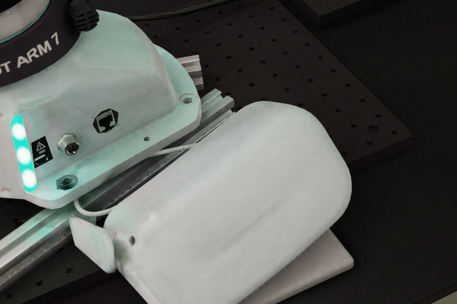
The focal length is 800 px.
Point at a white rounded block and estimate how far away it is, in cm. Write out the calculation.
Location: (214, 219)
Endpoints: (135, 289), (343, 159)
Size in pixels = √((343 - 135)² + (289 - 159)²) = 245 px
Actual size ≈ 17.9 cm
Distance from the camera = focal length · actual size / size in pixels = 800 · 17.9 / 245 = 58.4 cm
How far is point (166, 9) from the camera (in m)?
0.909
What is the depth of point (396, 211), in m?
0.653
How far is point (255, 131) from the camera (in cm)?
56.9
